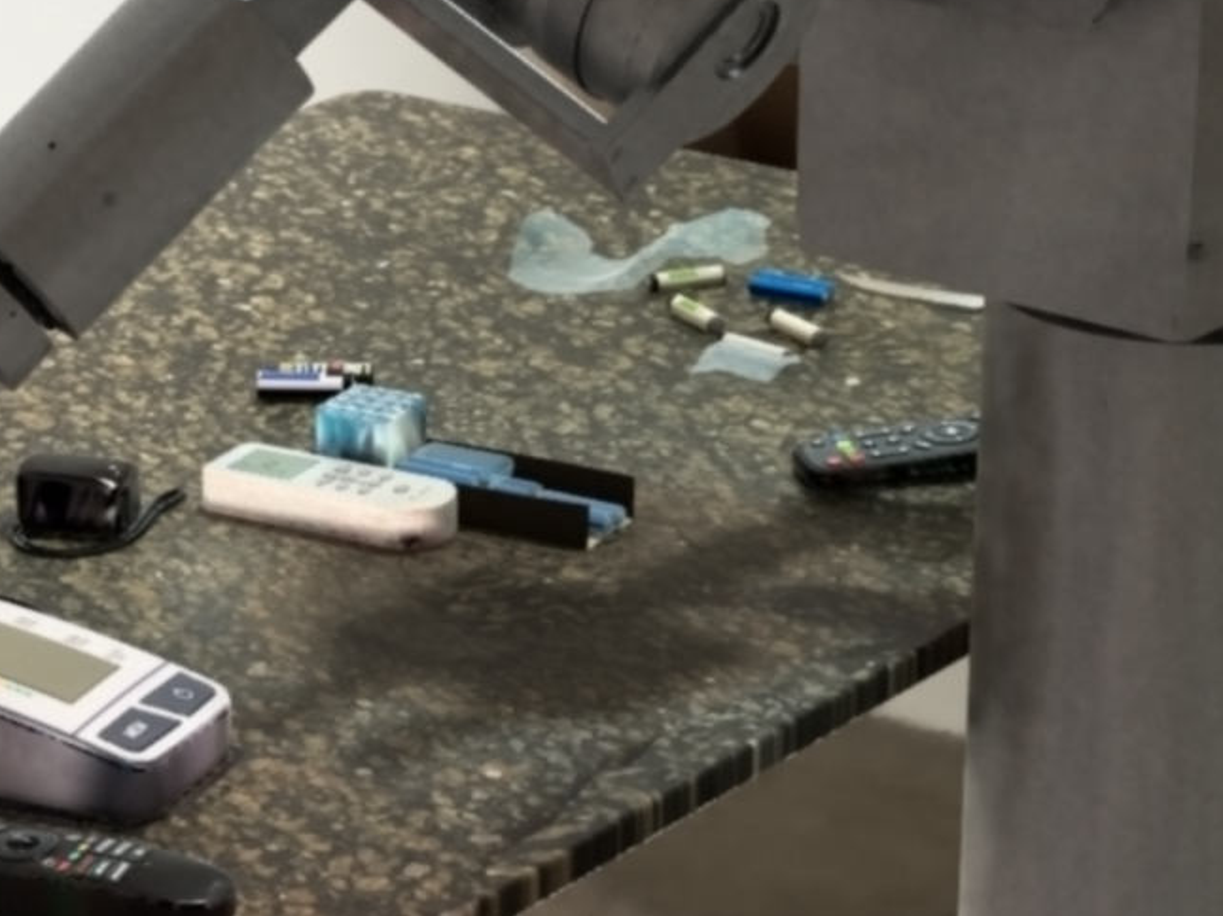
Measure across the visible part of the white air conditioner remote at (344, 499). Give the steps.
Real span ≈ 12.9 cm
Edge pixels: (202, 471), (455, 521)
Span in pixels = √((455 − 202)² + (521 − 471)²) = 258 px
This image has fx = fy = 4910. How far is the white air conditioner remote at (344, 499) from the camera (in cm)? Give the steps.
Depth = focal length × real span / span in pixels = 4910 × 12.9 / 258 = 245.5 cm
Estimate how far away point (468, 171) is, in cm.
286.4
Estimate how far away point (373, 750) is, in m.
2.112
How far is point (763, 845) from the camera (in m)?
2.790
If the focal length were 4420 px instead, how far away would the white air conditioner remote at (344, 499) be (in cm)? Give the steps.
Depth = focal length × real span / span in pixels = 4420 × 12.9 / 258 = 221.0 cm
